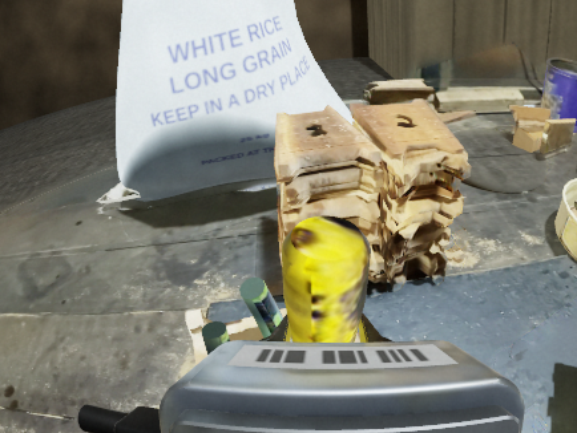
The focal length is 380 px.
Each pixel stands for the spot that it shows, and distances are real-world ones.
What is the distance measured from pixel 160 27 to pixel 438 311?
1.707 ft

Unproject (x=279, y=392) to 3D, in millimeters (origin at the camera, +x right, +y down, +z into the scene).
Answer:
(-1, 18, 35)

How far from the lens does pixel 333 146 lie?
0.394 metres

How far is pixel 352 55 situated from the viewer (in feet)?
5.612

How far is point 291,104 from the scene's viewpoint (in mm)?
538

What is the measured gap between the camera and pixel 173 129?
1.580ft

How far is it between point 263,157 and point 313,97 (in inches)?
4.85

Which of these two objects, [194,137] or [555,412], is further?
[194,137]

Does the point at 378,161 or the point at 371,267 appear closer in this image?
the point at 378,161

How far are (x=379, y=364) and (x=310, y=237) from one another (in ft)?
0.354

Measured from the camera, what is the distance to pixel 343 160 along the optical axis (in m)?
0.397

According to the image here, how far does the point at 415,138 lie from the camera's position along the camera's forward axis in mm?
384

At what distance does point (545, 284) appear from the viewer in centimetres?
42.4

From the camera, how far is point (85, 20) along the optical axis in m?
1.537

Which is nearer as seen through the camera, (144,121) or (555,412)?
(555,412)

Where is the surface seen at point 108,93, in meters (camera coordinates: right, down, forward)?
(-0.958, -0.642, 1.770)

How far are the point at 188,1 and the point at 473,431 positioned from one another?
562 mm
